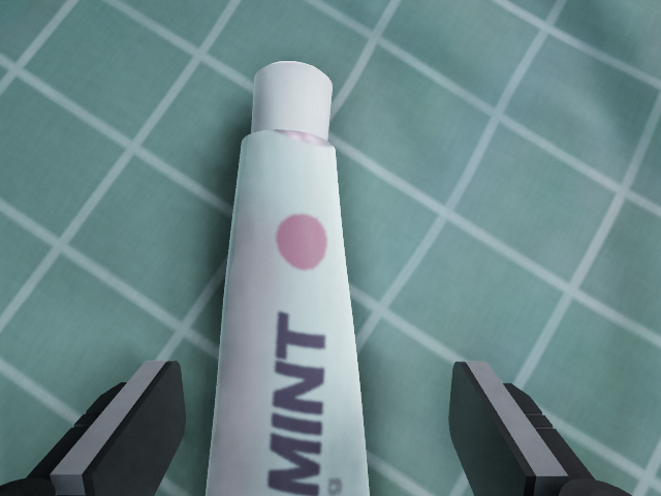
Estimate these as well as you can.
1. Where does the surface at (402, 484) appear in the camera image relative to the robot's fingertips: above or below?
below
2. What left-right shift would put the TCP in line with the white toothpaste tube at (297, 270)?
left: 5 millimetres
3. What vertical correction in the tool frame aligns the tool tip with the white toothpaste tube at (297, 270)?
up: 29 millimetres
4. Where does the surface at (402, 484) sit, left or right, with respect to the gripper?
right
